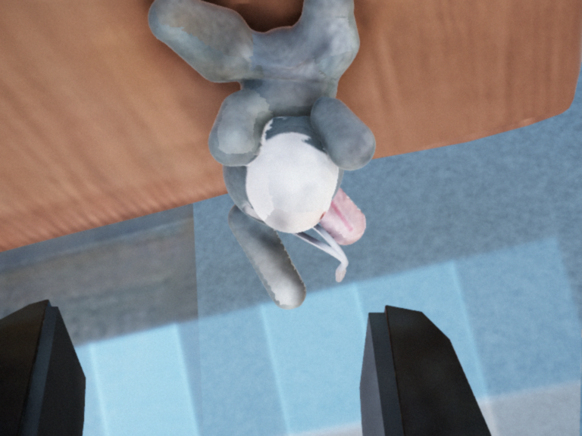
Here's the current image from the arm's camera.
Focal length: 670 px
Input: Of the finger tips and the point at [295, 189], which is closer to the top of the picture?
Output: the point at [295, 189]
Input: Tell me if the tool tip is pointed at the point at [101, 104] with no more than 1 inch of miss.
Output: no
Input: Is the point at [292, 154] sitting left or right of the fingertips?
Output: right
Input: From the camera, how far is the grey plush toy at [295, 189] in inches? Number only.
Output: 6.2
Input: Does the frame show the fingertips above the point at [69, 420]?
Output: yes
